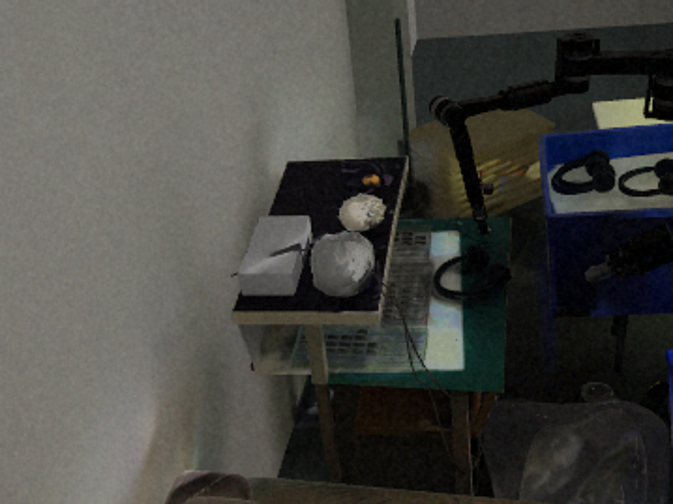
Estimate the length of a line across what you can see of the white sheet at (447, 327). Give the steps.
Real size ≈ 8.7 cm
Edge pixels: (427, 327), (463, 327)
Apparent size = 463 − 427 = 36 px
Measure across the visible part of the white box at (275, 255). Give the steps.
Real size ≈ 14.4 cm
Edge pixels: (246, 255), (305, 255)
Apparent size = 305 − 246 = 59 px
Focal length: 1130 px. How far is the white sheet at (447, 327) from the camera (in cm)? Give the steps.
Distance from the camera = focal length × real size / apparent size = 1130 × 8.7 / 36 = 273.1 cm
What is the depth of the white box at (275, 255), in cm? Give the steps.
Distance from the camera = focal length × real size / apparent size = 1130 × 14.4 / 59 = 275.8 cm
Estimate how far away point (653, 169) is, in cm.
344.7
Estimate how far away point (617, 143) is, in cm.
355.2
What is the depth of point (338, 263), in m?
2.589
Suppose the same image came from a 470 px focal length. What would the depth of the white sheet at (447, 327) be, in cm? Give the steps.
Distance from the camera = focal length × real size / apparent size = 470 × 8.7 / 36 = 113.6 cm
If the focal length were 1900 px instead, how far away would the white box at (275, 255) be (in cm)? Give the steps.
Distance from the camera = focal length × real size / apparent size = 1900 × 14.4 / 59 = 463.7 cm
